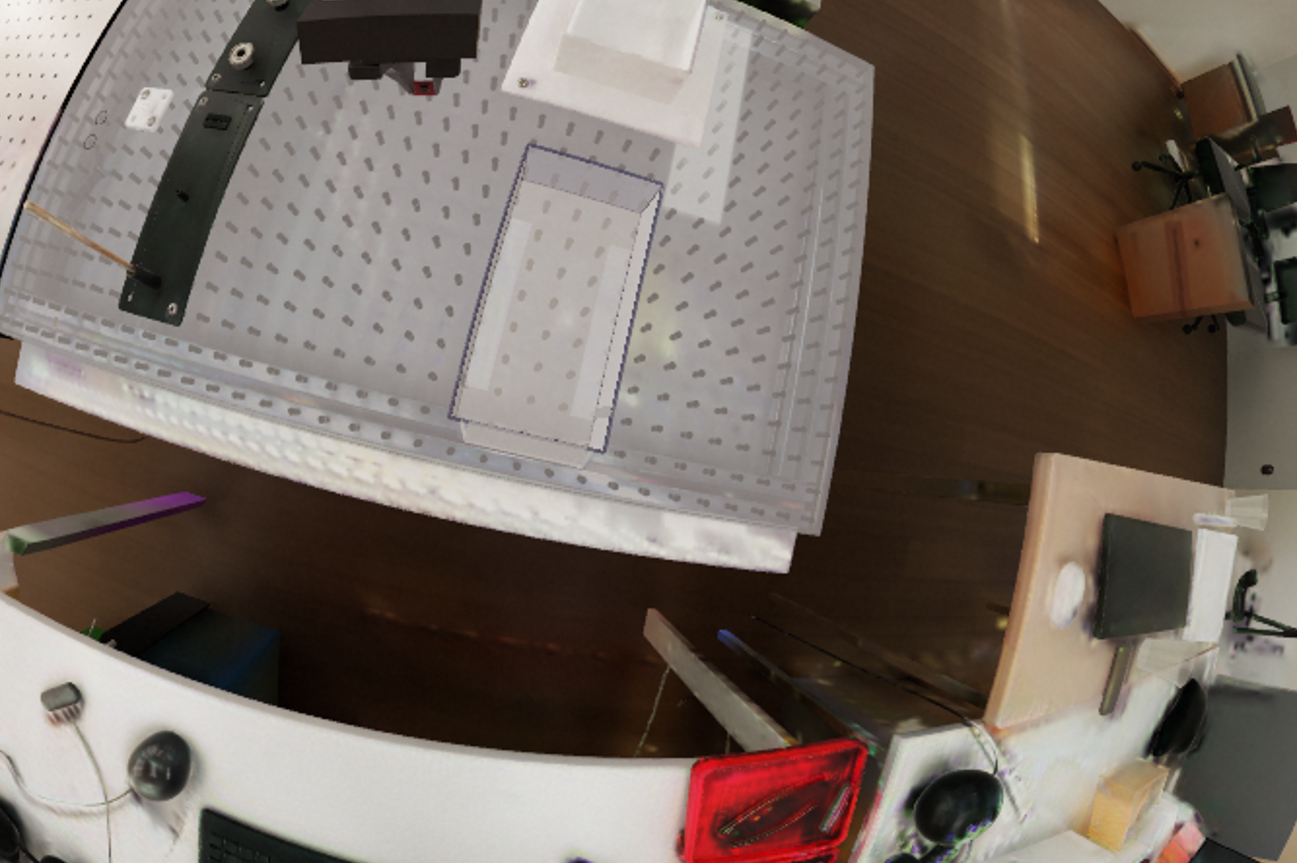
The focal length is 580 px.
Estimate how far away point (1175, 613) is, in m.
0.708
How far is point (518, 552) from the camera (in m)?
1.130
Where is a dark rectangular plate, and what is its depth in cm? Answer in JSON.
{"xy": [228, 133], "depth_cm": 34.7}
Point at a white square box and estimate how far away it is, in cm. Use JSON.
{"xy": [636, 16], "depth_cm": 45.8}
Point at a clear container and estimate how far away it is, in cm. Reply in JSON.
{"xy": [535, 352], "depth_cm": 41.5}
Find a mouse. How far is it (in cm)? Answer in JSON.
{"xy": [164, 751], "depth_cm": 31.0}
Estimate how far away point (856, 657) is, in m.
1.349
